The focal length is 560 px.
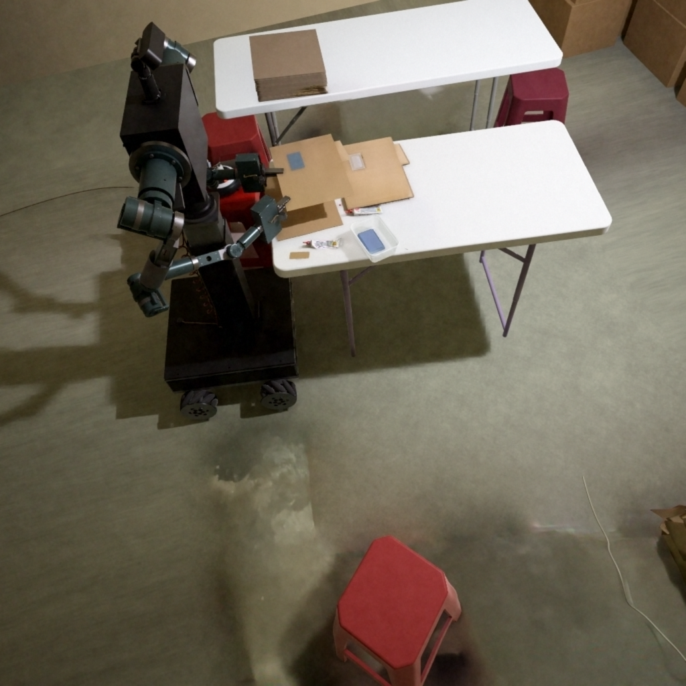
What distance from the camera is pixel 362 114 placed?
3.633 meters

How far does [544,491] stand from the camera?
7.352 ft

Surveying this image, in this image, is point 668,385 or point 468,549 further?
point 668,385

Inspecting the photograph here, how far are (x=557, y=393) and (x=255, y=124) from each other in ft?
6.692

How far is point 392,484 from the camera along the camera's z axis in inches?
90.69

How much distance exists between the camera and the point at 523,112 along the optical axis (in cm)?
292.6

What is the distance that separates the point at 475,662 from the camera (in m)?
1.941

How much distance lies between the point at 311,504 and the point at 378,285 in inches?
45.71

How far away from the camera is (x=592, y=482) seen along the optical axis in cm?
224.7

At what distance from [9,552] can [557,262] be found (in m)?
2.818

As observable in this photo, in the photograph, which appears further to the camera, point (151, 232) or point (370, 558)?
point (370, 558)

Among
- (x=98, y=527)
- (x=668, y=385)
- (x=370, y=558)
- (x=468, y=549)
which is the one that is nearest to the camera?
(x=370, y=558)

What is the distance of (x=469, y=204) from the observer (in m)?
2.078

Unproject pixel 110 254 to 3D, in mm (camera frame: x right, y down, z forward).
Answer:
(-1298, -493, 3126)

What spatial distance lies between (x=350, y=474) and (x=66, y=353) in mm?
1559

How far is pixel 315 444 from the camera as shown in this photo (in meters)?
2.423

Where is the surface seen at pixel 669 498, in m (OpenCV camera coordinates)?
(1.280, 0.608, 2.191)

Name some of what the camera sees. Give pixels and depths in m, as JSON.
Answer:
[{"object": "red stool", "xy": [396, 584], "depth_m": 1.686}, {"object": "flat brown cardboard", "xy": [327, 155], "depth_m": 2.132}, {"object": "clear plastic box", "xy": [390, 248], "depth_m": 1.917}]
